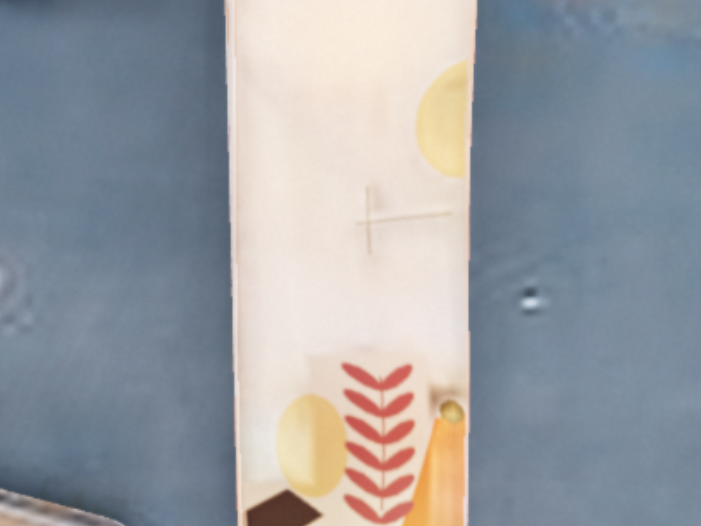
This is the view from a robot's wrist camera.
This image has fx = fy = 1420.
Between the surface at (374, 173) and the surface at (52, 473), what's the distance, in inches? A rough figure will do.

6 in

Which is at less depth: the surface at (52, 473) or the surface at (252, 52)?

the surface at (252, 52)

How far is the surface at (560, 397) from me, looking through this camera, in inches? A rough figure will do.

16 in

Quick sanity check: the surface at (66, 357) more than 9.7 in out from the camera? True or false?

true

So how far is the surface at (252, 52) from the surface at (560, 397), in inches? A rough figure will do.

6 in

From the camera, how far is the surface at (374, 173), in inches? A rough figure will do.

12 in

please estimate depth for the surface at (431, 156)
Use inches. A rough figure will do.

12 in

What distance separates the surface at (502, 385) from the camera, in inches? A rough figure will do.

16 in

